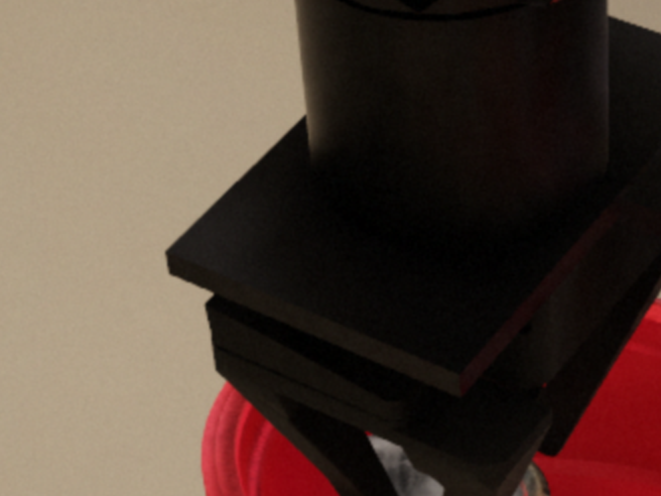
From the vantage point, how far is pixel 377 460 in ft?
1.854

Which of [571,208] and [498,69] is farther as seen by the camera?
[571,208]

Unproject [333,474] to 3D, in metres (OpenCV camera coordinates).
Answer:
(0.001, 0.046, 0.562)

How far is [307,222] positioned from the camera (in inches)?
20.42

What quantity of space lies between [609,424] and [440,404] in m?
0.139

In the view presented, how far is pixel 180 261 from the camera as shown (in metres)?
0.515

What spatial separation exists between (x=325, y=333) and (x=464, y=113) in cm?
4.8

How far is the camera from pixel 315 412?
551 mm

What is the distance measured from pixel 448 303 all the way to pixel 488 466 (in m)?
0.033

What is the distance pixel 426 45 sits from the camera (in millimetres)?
478

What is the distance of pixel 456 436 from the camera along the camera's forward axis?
1.688 ft

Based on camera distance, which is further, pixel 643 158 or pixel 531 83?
pixel 643 158

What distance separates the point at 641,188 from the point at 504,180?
0.025 m

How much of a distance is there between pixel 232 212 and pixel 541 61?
2.82 inches

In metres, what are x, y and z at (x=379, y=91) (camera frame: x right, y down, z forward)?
(0.009, -0.028, 0.488)

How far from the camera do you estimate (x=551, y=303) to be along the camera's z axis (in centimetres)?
50.9

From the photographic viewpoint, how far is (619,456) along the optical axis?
2.163 feet

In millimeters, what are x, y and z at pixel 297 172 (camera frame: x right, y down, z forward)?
(-6, -14, 530)

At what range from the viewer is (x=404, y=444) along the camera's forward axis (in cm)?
51.8

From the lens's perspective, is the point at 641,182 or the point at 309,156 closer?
the point at 641,182

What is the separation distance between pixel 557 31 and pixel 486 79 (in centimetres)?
1.5
